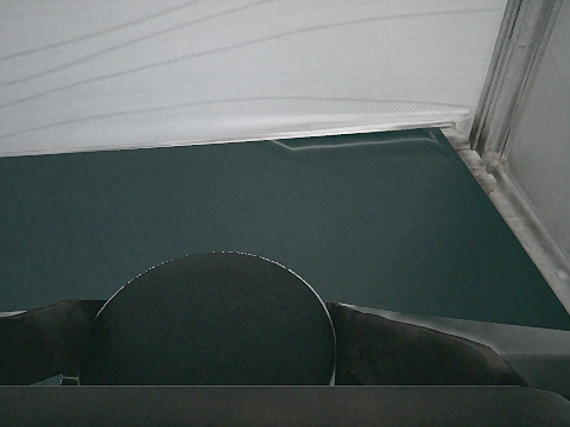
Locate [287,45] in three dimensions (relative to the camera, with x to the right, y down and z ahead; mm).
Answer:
(2, -125, 394)

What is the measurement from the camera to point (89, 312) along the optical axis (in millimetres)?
87

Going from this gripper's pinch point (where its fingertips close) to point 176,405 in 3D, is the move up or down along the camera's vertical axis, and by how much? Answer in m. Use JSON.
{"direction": "up", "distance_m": 0.016}

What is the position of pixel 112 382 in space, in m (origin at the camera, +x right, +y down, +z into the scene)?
(-0.027, 0.026, 0.081)

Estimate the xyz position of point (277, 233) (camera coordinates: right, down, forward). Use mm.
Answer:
(-5, 13, 339)

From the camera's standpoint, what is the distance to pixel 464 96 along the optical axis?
453 millimetres

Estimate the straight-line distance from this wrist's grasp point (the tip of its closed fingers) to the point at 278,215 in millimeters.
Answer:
248

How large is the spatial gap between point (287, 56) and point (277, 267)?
328mm

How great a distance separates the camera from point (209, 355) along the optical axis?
84mm

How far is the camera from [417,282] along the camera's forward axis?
310mm

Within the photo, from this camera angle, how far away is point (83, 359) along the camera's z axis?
0.084m

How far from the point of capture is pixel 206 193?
1.206 ft

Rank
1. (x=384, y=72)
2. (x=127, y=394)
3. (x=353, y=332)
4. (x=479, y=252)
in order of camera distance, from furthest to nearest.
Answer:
(x=384, y=72)
(x=479, y=252)
(x=353, y=332)
(x=127, y=394)

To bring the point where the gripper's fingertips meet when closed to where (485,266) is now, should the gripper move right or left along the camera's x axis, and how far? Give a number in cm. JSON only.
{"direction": "right", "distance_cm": 13.2}

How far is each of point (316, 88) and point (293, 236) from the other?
144 millimetres

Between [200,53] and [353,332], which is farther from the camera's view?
[200,53]

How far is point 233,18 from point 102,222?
0.169 meters

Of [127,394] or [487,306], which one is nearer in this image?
[127,394]

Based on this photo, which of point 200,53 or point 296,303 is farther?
point 200,53

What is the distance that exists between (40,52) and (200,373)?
358 millimetres

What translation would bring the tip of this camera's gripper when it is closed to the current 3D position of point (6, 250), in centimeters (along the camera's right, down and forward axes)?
(-16.0, -0.2, 21.8)

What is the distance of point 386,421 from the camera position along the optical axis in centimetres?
2.4

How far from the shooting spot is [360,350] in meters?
0.070

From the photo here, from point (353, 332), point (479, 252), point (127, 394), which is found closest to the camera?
point (127, 394)

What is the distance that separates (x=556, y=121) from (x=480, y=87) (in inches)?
3.09

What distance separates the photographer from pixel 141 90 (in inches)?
15.78

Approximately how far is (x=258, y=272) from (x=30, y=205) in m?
0.308
